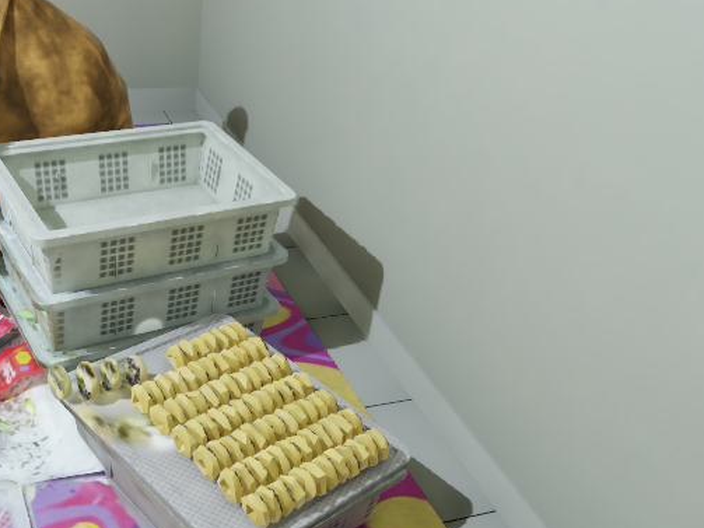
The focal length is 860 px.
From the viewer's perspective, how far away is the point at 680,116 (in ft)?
4.700

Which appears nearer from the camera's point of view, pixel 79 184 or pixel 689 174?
pixel 689 174

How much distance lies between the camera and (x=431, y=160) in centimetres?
208.7

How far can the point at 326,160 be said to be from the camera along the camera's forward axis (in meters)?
2.607

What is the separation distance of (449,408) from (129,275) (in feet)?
2.703

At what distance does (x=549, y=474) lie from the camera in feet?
5.844

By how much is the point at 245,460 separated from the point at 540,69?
3.052 feet

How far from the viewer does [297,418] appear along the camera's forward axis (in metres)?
1.749

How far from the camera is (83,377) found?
173.4 centimetres

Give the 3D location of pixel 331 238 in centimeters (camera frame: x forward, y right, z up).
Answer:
(262.9, -6.7, 7.4)

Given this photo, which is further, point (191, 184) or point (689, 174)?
point (191, 184)

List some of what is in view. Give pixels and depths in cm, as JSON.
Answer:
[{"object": "white plastic crates", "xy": [87, 191], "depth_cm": 221.1}, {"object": "plastic crate", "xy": [209, 294], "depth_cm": 208.0}, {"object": "donuts", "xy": [228, 436], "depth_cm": 165.4}]

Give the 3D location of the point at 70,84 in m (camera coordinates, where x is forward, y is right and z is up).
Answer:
(2.176, -0.718, 0.457)

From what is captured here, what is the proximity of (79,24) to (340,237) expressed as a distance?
0.930 meters

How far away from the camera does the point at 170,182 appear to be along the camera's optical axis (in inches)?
92.27

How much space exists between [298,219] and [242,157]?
2.066 ft

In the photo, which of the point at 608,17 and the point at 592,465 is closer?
the point at 608,17

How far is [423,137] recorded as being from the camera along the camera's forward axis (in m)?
2.113
